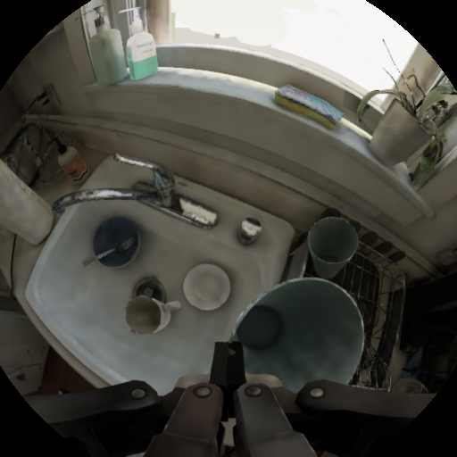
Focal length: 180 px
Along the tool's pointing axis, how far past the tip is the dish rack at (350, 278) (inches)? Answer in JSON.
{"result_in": 12.4}
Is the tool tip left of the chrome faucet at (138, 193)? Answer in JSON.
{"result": false}
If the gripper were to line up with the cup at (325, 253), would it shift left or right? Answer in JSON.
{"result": "right"}
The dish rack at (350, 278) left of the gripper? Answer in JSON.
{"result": false}
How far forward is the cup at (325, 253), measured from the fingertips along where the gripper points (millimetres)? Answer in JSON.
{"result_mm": 281}
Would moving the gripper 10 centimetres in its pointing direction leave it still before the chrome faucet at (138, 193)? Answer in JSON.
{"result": true}
